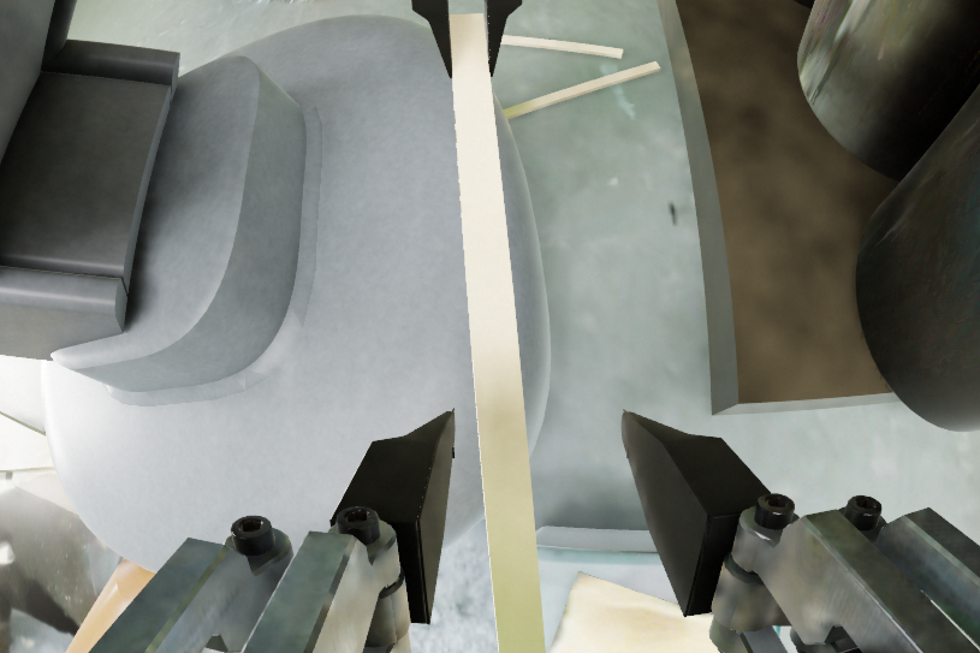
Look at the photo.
(1) How should I move — left/right, up/down — so the gripper aims at the pale wooden slat at [505, 435]?
Solution: left: 0.8 centimeters; down: 1.5 centimeters
(2) Measure the sideways offset of the point at [640, 561] from the jaws.
a) right: 9.2 centimeters
b) left: 9.2 centimeters
Solution: a) right: 9.2 centimeters
(3) Work out how far left or right the point at [272, 509] is from the claw.
a) right: 15.5 centimeters
b) left: 15.5 centimeters
Solution: b) left: 15.5 centimeters
(4) Find the offset of the point at [230, 110] from the fingertip point, expressed in the gripper frame.
a) left: 19.1 centimeters; down: 12.9 centimeters; forward: 19.1 centimeters
b) right: 19.1 centimeters; down: 12.9 centimeters; forward: 19.1 centimeters
c) left: 19.1 centimeters; up: 12.9 centimeters; forward: 19.1 centimeters
d) right: 19.1 centimeters; up: 12.9 centimeters; forward: 19.1 centimeters
Solution: c) left: 19.1 centimeters; up: 12.9 centimeters; forward: 19.1 centimeters
(5) Robot, how far up or down in your own frame do you need to shift to line up with the point at [640, 561]?
a) down: 18.9 centimeters
b) up: 18.9 centimeters
Solution: a) down: 18.9 centimeters
